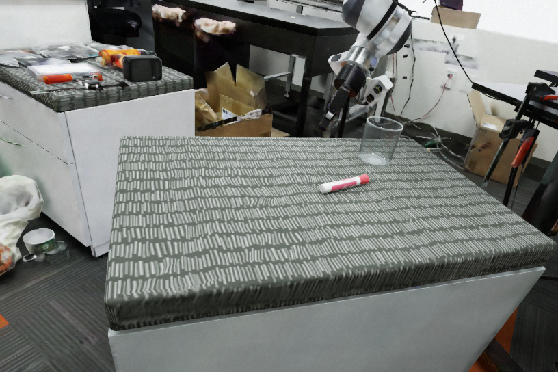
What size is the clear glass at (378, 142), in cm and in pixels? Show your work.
Actual size ≈ 11.9 cm
Edges: (371, 165), (386, 117)
Size in the image = sqrt((386 - 371)^2 + (165 - 117)^2) = 50 px
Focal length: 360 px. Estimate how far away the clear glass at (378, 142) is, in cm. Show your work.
Depth = focal length * actual size / size in the image = 360 * 11.9 / 50 = 85.7 cm
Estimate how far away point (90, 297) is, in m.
1.139
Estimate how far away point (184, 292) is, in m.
0.446
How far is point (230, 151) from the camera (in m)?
0.777
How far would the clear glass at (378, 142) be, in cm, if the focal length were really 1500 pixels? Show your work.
Depth = focal length * actual size / size in the image = 1500 * 11.9 / 50 = 357.0 cm
